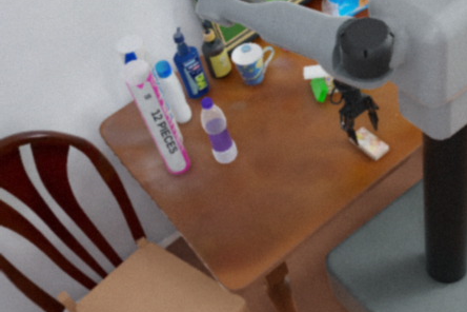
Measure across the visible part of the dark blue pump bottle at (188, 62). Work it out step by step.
Physical size ~ 7.6 cm
Opposite edges: (175, 67), (199, 58)
Size in the image = sqrt((199 - 175)**2 + (67 - 58)**2) = 26 px
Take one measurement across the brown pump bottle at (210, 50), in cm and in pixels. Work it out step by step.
Physical size ~ 7.3 cm
Opposite edges: (202, 54), (224, 46)
Size in the image = sqrt((224 - 202)**2 + (54 - 46)**2) = 23 px
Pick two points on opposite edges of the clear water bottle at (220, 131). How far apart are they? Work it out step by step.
Physical size ~ 5.7 cm
Opposite edges: (208, 137), (228, 129)
Size in the image = sqrt((228 - 208)**2 + (137 - 129)**2) = 22 px
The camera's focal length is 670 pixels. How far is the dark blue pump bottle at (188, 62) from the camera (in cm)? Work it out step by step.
Depth = focal length * physical size / size in the image = 670 * 7.6 / 26 = 195.8 cm
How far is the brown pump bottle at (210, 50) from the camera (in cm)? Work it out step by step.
Depth = focal length * physical size / size in the image = 670 * 7.3 / 23 = 212.7 cm
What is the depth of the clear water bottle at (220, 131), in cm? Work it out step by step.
Depth = focal length * physical size / size in the image = 670 * 5.7 / 22 = 173.6 cm
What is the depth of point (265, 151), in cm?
189.3
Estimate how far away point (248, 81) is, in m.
2.054
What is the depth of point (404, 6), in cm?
123.5
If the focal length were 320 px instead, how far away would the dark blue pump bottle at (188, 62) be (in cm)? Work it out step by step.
Depth = focal length * physical size / size in the image = 320 * 7.6 / 26 = 93.5 cm
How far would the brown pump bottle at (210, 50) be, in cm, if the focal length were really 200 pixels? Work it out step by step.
Depth = focal length * physical size / size in the image = 200 * 7.3 / 23 = 63.5 cm
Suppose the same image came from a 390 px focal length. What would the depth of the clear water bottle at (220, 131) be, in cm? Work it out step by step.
Depth = focal length * physical size / size in the image = 390 * 5.7 / 22 = 101.0 cm
